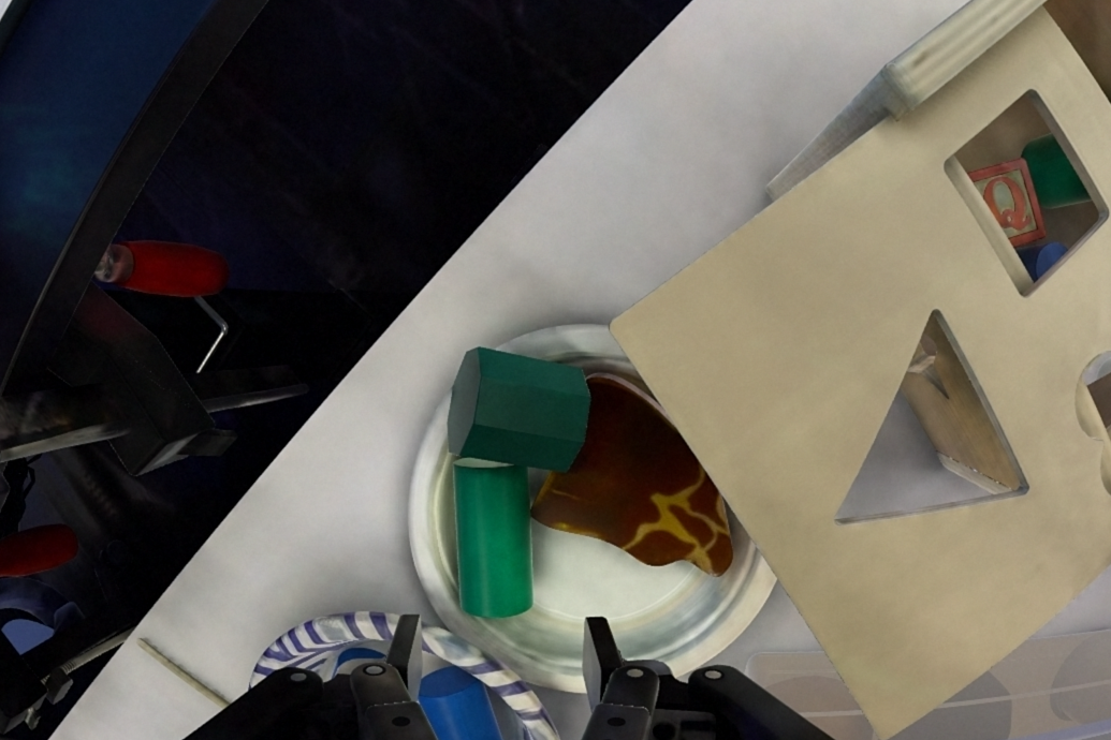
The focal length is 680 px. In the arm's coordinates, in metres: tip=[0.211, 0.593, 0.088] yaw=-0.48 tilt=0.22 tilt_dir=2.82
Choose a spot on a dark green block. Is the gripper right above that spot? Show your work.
Dark green block: pixel (536, 424)
Where the gripper would land: (540, 559)
Error right in the image ≈ 0.004 m
Error up in the image ≈ 0.065 m
Image right, in the arm's axes = (cos(yaw), sin(yaw)) = (cos(-0.48), sin(-0.48)) = (0.887, -0.462)
Image up, in the arm's axes = (-sin(yaw), cos(yaw)) = (0.462, 0.887)
Move = error right × image right + error up × image up = 0.004 × (0.887, -0.462) + 0.065 × (0.462, 0.887) = (0.034, 0.056) m
New position = tip + move = (0.211, 0.593) + (0.034, 0.056) = (0.245, 0.649) m
Length of the move = √(0.034² + 0.056²) = 0.066 m
Lined up (within 0.02 m)? 0.066 ≥ 0.02, so no
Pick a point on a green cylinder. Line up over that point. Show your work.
Green cylinder: pixel (501, 591)
Where the gripper would land: (540, 559)
Error right in the image ≈ -0.011 m
Error up in the image ≈ -0.003 m
Image right, in the arm's axes = (cos(yaw), sin(yaw)) = (cos(-0.48), sin(-0.48)) = (0.887, -0.462)
Image up, in the arm's axes = (-sin(yaw), cos(yaw)) = (0.462, 0.887)
Move = error right × image right + error up × image up = -0.011 × (0.887, -0.462) + (-0.003) × (0.462, 0.887) = (-0.011, 0.002) m
New position = tip + move = (0.211, 0.593) + (-0.011, 0.002) = (0.200, 0.595) m
Length of the move = √((-0.011)² + 0.002²) = 0.011 m
Lined up before moving (within 0.02 m)? 0.011 < 0.02, so yes
